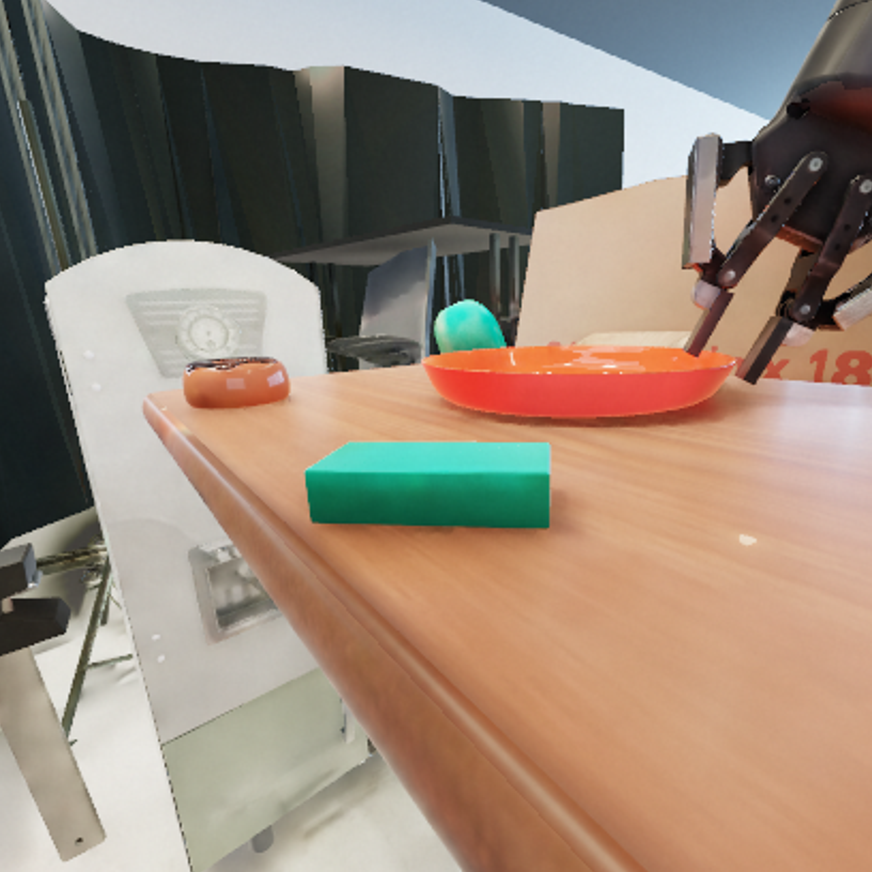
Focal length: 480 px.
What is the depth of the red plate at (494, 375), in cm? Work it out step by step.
Physical size ≈ 14.8 cm
Edges: (431, 381), (724, 381)
Apparent size = 724 − 431 = 293 px
Depth = focal length × physical size / apparent size = 480 × 14.8 / 293 = 24.2 cm
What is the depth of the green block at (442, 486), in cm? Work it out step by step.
Physical size ≈ 6.0 cm
Edges: (306, 486), (550, 486)
Apparent size = 550 − 306 = 244 px
Depth = focal length × physical size / apparent size = 480 × 6.0 / 244 = 11.8 cm
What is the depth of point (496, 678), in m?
0.07
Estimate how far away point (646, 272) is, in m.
0.45
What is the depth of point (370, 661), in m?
0.08
